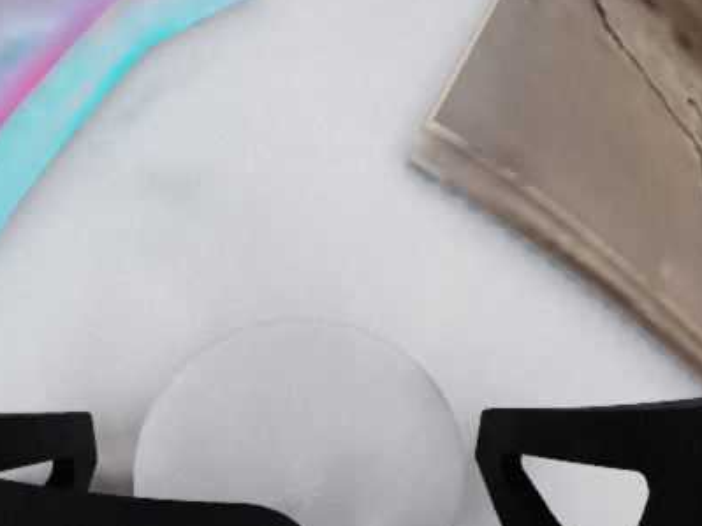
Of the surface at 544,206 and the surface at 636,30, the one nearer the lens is the surface at 544,206.
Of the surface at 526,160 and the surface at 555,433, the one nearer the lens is the surface at 555,433.
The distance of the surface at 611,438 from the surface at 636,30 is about 16.8 cm.
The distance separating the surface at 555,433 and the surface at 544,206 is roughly 7.1 cm.
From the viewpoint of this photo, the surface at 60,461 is 8.6 cm away.
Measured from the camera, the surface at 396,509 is 7.7 cm away.
